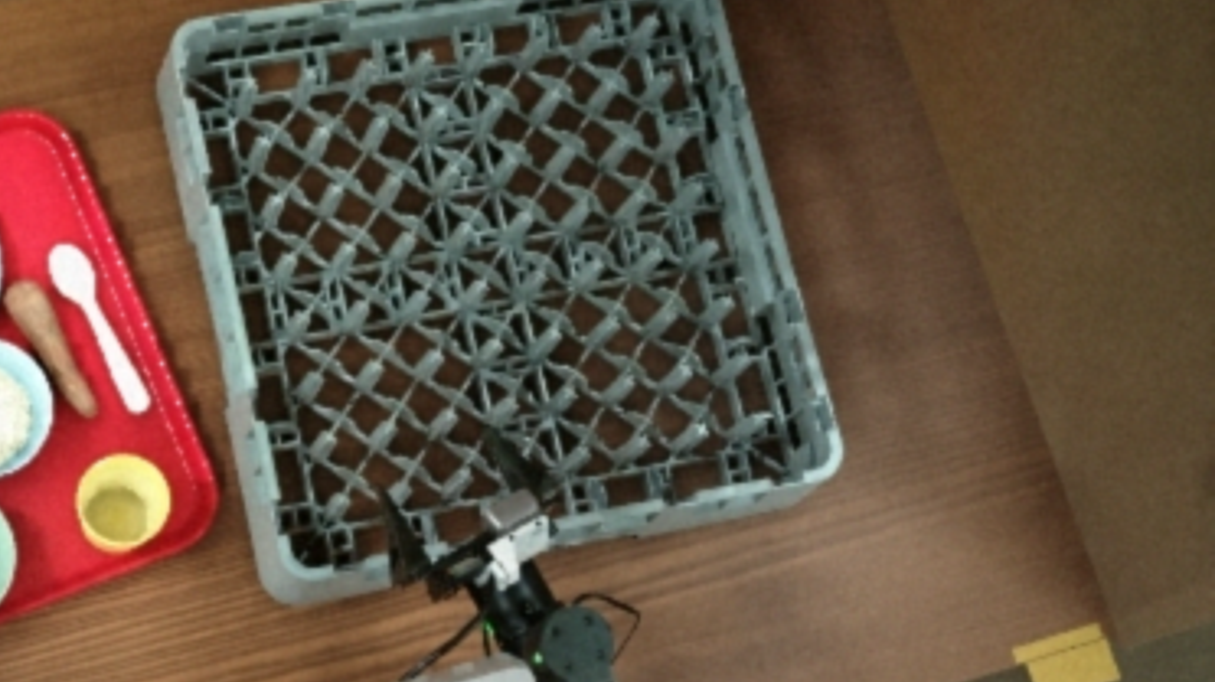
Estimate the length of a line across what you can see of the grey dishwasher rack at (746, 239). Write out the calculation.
Physical size ≈ 52.0 cm
Edges: (212, 322), (773, 205)
Apparent size = √((773 − 212)² + (322 − 205)²) = 573 px
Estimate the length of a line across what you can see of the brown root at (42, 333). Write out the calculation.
Physical size ≈ 12.3 cm
Edges: (17, 283), (82, 413)
Apparent size = √((82 − 17)² + (413 − 283)²) = 145 px
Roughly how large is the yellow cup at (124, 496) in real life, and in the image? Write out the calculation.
Physical size ≈ 8.2 cm
Edges: (124, 453), (124, 550)
Apparent size = 550 − 453 = 97 px
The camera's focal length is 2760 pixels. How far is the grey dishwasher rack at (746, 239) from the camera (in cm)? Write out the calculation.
Depth = focal length × physical size / apparent size = 2760 × 52.0 / 573 = 250.5 cm
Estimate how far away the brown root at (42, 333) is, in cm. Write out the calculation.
Depth = focal length × physical size / apparent size = 2760 × 12.3 / 145 = 234.1 cm
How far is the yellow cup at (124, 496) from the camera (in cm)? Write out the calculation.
Depth = focal length × physical size / apparent size = 2760 × 8.2 / 97 = 233.3 cm
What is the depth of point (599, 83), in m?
2.511
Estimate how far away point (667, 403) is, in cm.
243.3
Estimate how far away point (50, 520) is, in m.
2.307
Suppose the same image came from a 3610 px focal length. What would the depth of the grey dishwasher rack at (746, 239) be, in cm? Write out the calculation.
Depth = focal length × physical size / apparent size = 3610 × 52.0 / 573 = 327.6 cm
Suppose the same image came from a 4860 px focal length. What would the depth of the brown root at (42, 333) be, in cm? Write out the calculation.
Depth = focal length × physical size / apparent size = 4860 × 12.3 / 145 = 412.3 cm
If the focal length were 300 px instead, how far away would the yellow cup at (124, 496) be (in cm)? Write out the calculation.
Depth = focal length × physical size / apparent size = 300 × 8.2 / 97 = 25.4 cm
